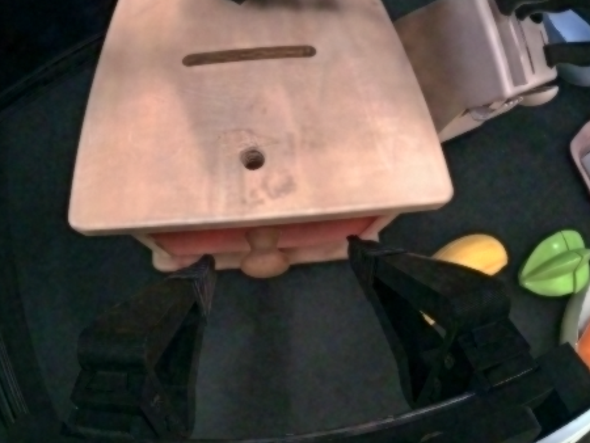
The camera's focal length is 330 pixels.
Between the wooden toy coin box seen at (163,144) and the green toy vegetable seen at (548,281), the one that lies farther from the camera is the green toy vegetable.
Looking through the camera, the spot at (540,29) is about 147 mm away.
The distance separating the wooden toy coin box seen at (163,144) and the green toy vegetable seen at (548,281) is roughly 265 mm.
